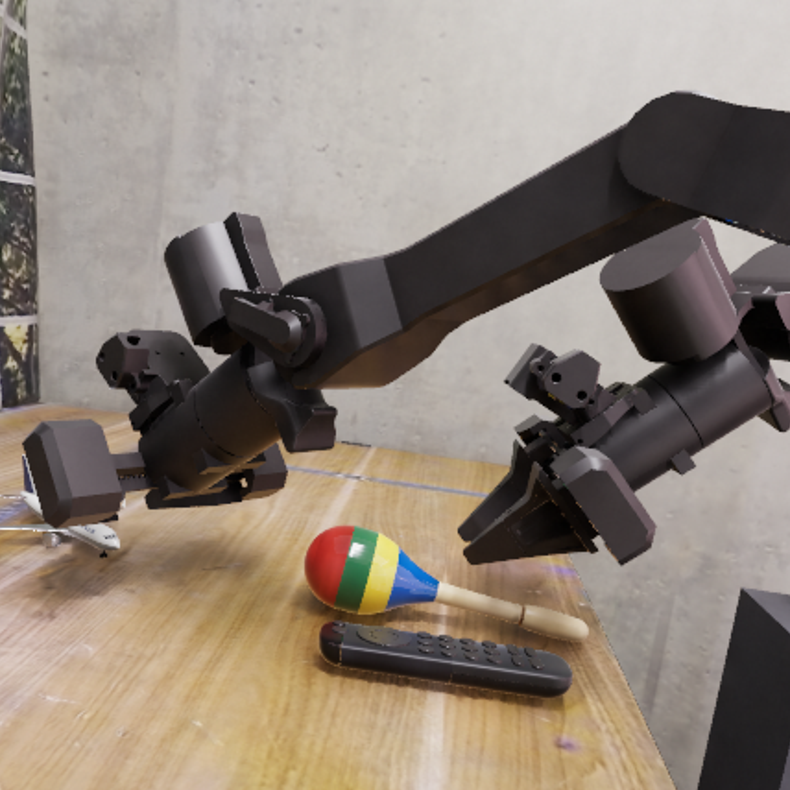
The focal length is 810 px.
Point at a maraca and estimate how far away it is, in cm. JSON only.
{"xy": [379, 567], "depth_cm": 52.3}
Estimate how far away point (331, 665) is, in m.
0.466
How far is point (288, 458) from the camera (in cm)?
103.2
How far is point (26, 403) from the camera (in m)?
1.230
